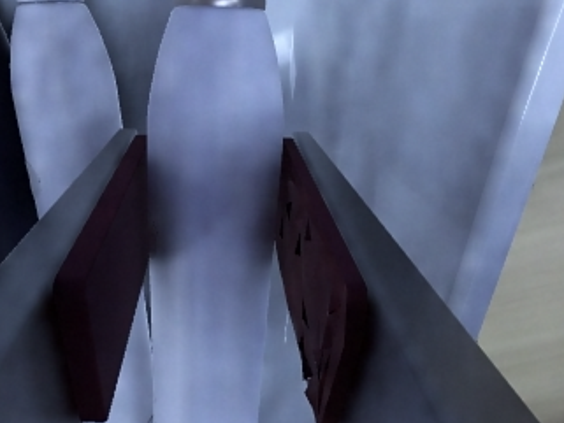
> closer one? the spot at pixel <366, 253> / the spot at pixel <408, 174>
(1) the spot at pixel <366, 253> (2) the spot at pixel <408, 174>
(1)
> closer one? the spot at pixel <329, 57> / the white electric toothbrush at <232, 227>
(1) the spot at pixel <329, 57> (2) the white electric toothbrush at <232, 227>
(2)
> closer one? the spot at pixel <390, 215> / the spot at pixel <527, 253>
(1) the spot at pixel <390, 215> (2) the spot at pixel <527, 253>
(1)
> closer one? the spot at pixel <20, 362> / the spot at pixel <143, 143>
(1) the spot at pixel <20, 362> (2) the spot at pixel <143, 143>
(1)
> Can you measure the white electric toothbrush at <232, 227> to the spot at pixel <143, 143>?
(1) 3.8 cm (2) 10.8 cm (3) 2.2 cm (4) 6.4 cm
(3)
> Between the spot at pixel <408, 174> and the spot at pixel <329, 57>, what's the distance?
(1) 2.3 cm (2) 4.2 cm (3) 7.6 cm (4) 13.8 cm
(2)
